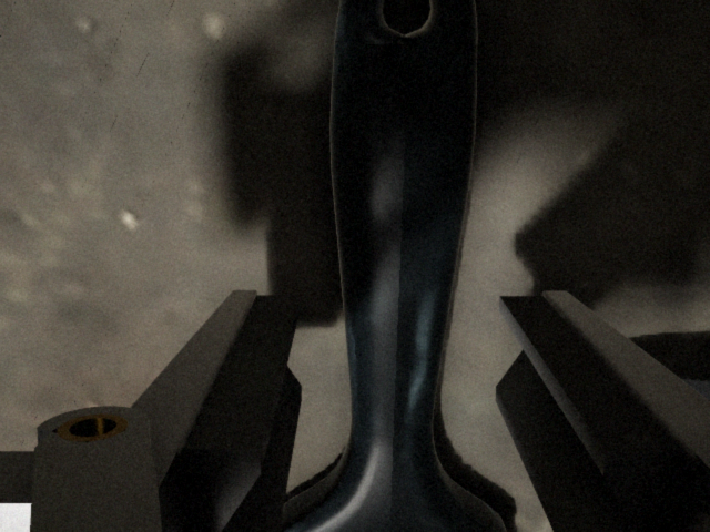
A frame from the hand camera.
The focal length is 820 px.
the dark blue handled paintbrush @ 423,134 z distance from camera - 13.7 centimeters
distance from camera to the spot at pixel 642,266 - 16.0 centimeters
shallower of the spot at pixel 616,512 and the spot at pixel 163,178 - the spot at pixel 616,512
